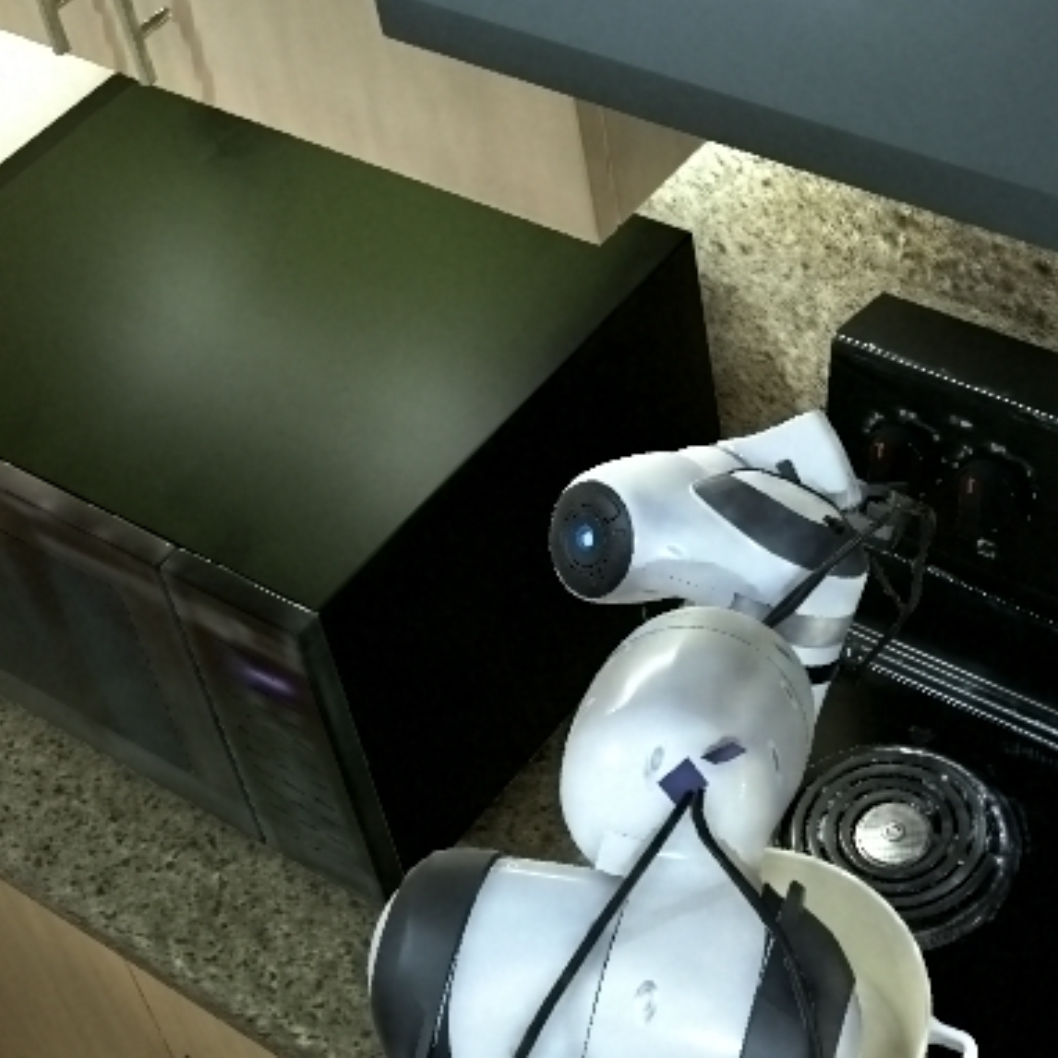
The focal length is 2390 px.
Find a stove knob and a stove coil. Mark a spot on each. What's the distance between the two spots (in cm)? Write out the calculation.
Stove knob: pixel (984, 491), depth ~ 163.2 cm
Stove coil: pixel (901, 848), depth ~ 171.5 cm
Difference in the image plane ~ 26.1 cm
Depth difference = 171.5 - 163.2 = 8.3 cm
Distance = sqrt(difference in the image plane**2 + depth difference**2) = sqrt(26.1**2 + 8.3**2) = 27.4 cm
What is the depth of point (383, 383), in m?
1.747
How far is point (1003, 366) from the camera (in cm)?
165.4
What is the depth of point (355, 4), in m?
1.435
